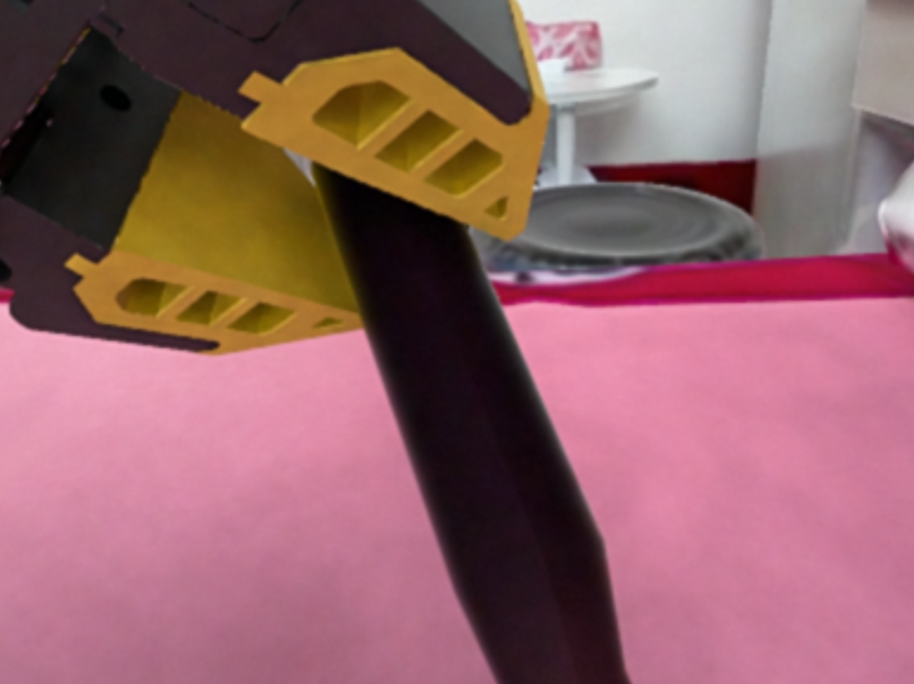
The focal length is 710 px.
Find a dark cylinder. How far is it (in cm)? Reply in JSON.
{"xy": [427, 360], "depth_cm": 11.4}
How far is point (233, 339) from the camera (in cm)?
13.7
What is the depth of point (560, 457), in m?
0.108
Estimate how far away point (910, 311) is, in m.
0.331
